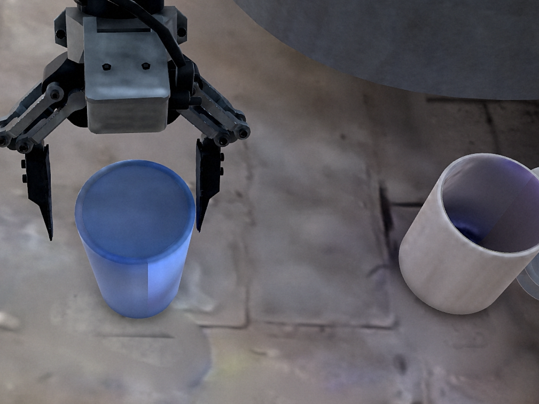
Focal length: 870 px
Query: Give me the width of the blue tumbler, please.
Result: 7.3 centimeters, roughly.
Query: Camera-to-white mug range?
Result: Roughly 58.9 centimeters from the viewpoint.
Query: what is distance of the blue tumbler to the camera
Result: Roughly 55.3 centimeters from the viewpoint.
